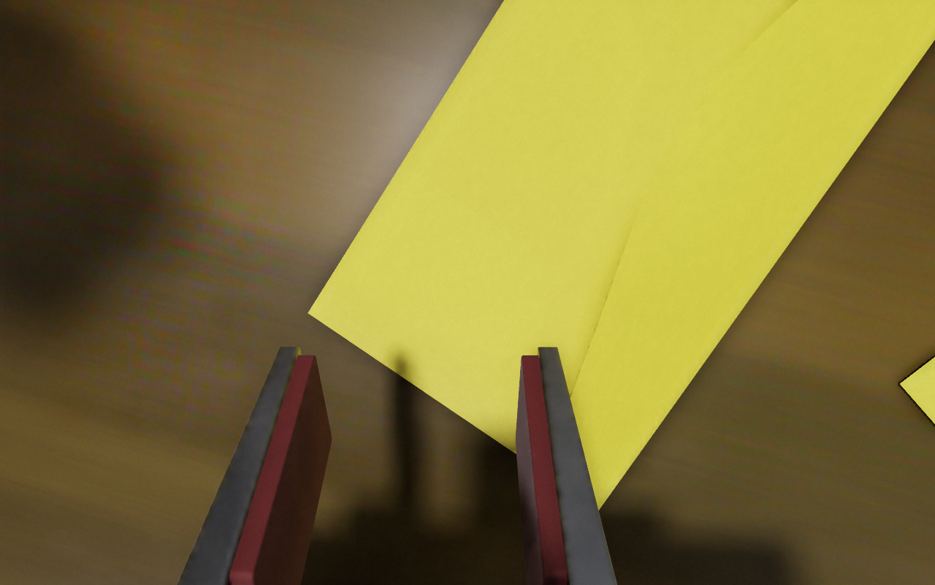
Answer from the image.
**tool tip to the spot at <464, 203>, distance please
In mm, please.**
I'd put it at 86 mm.

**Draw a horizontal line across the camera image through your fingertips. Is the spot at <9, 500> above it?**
No.

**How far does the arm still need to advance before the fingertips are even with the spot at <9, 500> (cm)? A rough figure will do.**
It's 5 cm.

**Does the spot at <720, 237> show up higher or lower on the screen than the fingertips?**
The spot at <720, 237> is higher in the picture.

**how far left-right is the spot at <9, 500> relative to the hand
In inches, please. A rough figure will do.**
6 in left to line up with the spot at <9, 500>.

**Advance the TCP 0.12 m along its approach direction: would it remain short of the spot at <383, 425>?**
no

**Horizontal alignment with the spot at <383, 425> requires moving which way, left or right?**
Left, judging by the image.

